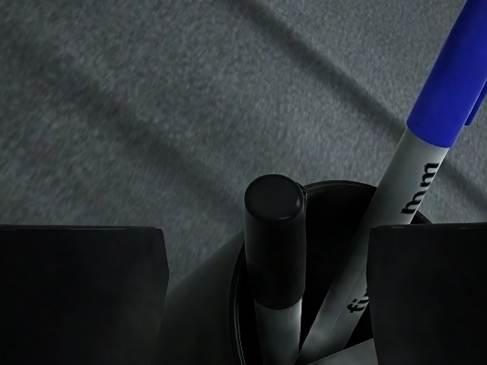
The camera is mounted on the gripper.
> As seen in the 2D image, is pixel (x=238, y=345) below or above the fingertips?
below
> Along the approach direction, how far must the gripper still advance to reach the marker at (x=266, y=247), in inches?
roughly 0.4 inches
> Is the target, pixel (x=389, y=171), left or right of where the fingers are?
right
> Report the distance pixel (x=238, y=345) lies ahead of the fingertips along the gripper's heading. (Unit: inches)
roughly 0.4 inches
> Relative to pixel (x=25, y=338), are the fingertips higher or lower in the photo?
higher
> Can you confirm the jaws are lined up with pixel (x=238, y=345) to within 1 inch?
no
